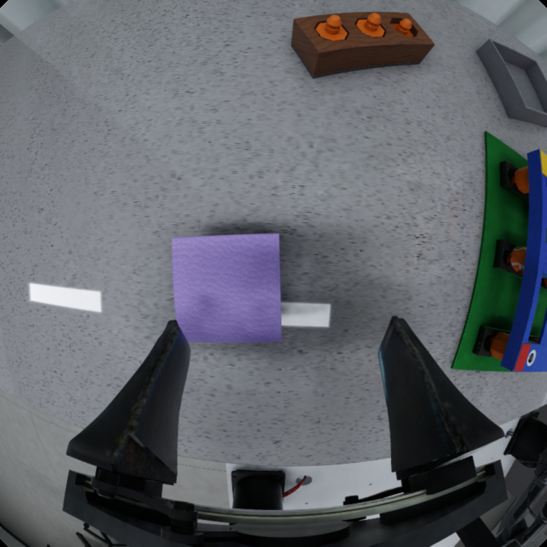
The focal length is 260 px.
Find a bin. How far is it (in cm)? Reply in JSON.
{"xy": [510, 92], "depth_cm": 16.5}
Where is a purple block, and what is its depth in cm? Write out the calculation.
Pixel: (230, 289)
Opposite edges: (225, 235), (228, 342)
Size in pixels = sqrt((228 - 225)^2 + (342 - 235)^2) = 107 px
Real size: about 5.8 cm
Distance from the camera = focal length * real size / size in pixels = 260 * 5.8 / 107 = 14.1 cm
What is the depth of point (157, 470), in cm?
7.1
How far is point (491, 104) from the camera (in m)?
0.186
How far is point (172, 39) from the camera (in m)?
0.180
